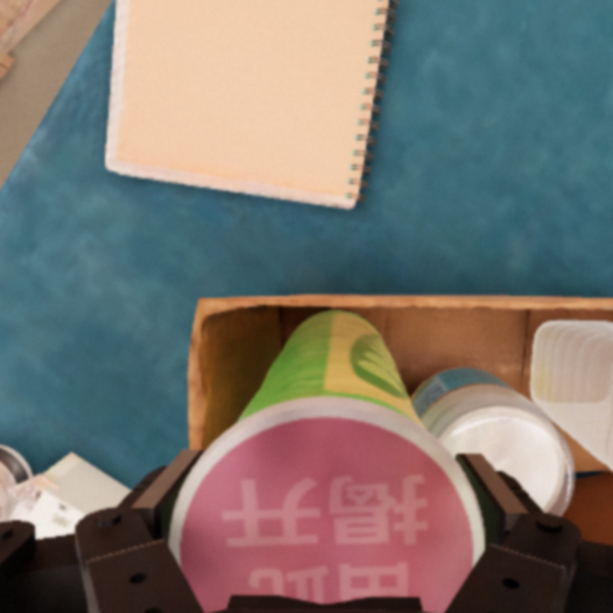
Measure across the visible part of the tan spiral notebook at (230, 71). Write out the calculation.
Physical span ≈ 15.6 cm
Endpoints: (112, 63), (384, 82)
Apparent span = √((384 - 112)² + (82 - 63)²) = 273 px
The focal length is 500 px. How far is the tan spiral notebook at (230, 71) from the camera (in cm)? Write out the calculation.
Distance = focal length · physical span / apparent span = 500 · 15.6 / 273 = 28.6 cm
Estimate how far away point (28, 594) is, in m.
0.09
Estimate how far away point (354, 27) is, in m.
0.28
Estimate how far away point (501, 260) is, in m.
0.31
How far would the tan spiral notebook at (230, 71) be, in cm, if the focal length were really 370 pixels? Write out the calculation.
Distance = focal length · physical span / apparent span = 370 · 15.6 / 273 = 21.1 cm
